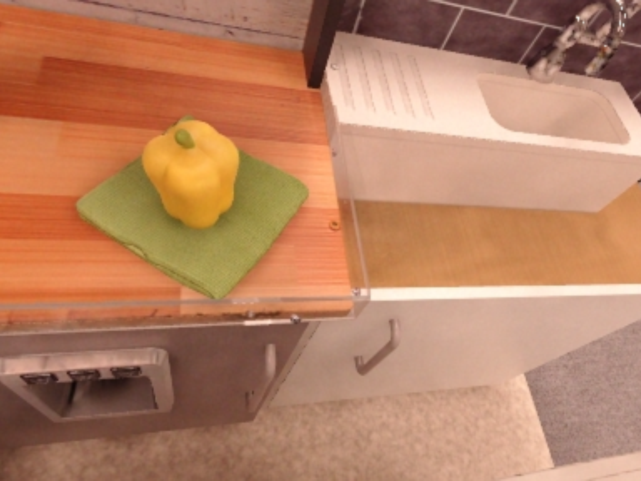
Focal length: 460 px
If I'm looking through this camera, how far away is the yellow pepper at pixel [204, 161]? -> 25.4 cm
Depth estimate for the white cabinet at pixel [458, 321], please. -> 47.4 cm
depth of point [469, 59] -> 44.1 cm
